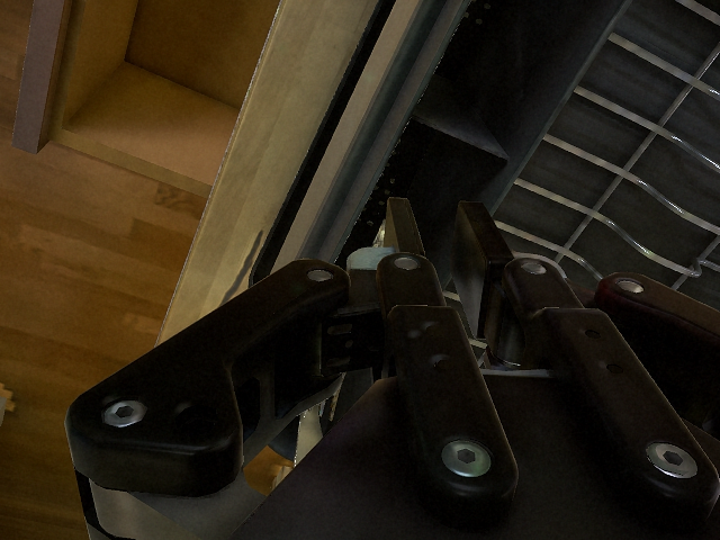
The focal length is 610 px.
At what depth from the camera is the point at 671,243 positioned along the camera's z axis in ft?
1.365

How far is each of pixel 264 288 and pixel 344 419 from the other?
3.3 centimetres

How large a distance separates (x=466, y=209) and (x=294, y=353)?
0.064m

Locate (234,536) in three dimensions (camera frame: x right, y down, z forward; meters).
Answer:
(-0.015, 0.032, 0.073)

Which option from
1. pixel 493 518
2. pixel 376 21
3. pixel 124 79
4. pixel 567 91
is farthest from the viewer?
pixel 124 79

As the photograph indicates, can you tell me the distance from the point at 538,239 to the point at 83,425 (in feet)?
1.143

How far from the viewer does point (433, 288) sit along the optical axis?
0.117 meters

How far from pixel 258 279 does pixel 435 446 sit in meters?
0.338

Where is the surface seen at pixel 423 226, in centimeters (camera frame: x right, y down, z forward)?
(3.2, -2.2, 30.8)

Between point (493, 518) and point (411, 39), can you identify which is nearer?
point (493, 518)

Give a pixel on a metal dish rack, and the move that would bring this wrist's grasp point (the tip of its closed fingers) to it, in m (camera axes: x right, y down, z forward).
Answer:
[695,271], offset (0.186, 0.012, 0.203)

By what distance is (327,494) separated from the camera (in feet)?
0.247

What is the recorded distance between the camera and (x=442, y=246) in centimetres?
28.4

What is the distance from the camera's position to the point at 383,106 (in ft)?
0.855

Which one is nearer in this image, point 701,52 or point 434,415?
point 434,415

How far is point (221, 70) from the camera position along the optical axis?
59.4 centimetres

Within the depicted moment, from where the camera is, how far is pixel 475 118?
0.915ft

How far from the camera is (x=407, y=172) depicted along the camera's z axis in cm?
29.7
